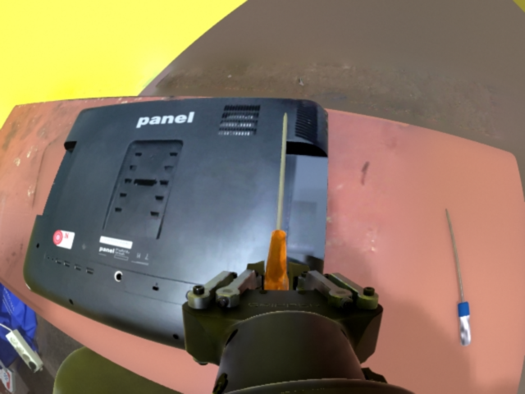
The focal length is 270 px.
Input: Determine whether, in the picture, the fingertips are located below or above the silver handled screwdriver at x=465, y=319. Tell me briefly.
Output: In the picture, the fingertips are above the silver handled screwdriver at x=465, y=319.
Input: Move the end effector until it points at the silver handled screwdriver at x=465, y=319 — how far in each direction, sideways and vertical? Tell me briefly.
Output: 23.7 cm right and 9.3 cm down, then it's aligned.
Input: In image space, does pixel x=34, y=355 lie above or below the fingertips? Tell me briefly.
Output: Pixel x=34, y=355 appears below the fingertips in the camera image.
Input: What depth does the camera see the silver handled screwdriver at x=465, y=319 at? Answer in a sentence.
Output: I'd say 24.3 cm.
